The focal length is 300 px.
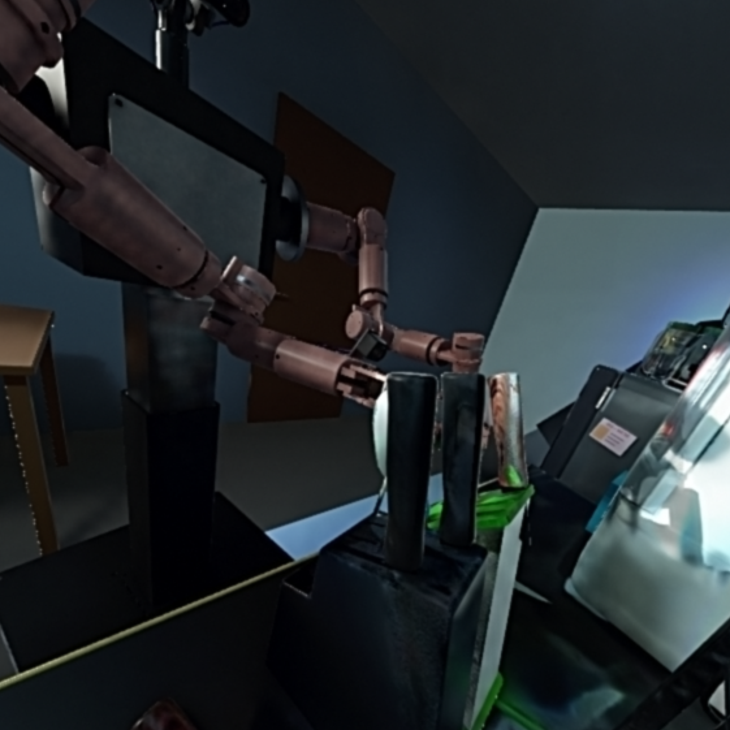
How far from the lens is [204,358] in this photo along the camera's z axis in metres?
0.691

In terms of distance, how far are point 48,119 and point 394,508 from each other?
63.6 cm

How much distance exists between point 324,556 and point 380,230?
0.822 m

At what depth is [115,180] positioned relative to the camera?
0.305 m

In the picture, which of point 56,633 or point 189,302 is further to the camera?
point 56,633

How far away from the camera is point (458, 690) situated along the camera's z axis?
0.144 m

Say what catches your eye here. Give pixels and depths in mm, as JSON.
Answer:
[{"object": "black knife block", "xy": [405, 647], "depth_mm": 135}]

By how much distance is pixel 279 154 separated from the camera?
669 millimetres

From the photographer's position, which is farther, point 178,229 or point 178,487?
point 178,487

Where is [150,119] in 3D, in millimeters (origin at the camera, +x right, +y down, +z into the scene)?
(-273, -309, 525)

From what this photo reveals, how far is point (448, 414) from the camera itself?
167 millimetres

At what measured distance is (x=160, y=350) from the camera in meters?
0.628

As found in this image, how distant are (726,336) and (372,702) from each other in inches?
19.56

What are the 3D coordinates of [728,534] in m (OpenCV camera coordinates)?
(0.412, 0.192, 0.240)

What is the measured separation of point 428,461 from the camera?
0.461 ft

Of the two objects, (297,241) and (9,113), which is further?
(297,241)

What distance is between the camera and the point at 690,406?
11.42 inches

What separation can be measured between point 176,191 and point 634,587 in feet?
2.889
